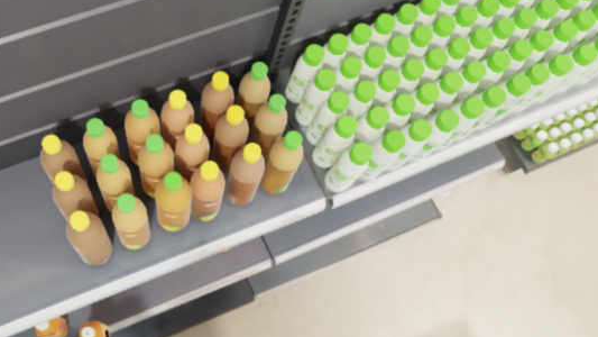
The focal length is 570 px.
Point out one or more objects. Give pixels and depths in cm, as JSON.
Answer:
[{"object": "green capped tea bottle", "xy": [286, 163], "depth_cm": 102.6}, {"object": "yellow capped drink bottle", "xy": [83, 226], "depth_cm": 85.8}]

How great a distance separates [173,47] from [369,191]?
0.529 meters

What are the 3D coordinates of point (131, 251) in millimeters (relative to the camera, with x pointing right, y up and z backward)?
(-328, -162, -1070)

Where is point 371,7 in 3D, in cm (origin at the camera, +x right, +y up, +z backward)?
(14.2, 33.2, -121.0)

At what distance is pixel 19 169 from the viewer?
1.079 m

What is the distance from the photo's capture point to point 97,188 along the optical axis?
3.607 ft

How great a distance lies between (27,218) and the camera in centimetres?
104.7

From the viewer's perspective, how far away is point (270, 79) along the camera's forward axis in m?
1.233

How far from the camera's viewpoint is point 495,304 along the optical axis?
2.677 meters

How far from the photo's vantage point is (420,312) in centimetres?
259.0

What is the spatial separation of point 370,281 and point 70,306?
174.6cm

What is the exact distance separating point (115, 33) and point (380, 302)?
1.996 m

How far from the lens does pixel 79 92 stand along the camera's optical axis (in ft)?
3.110

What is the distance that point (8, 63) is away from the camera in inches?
30.60
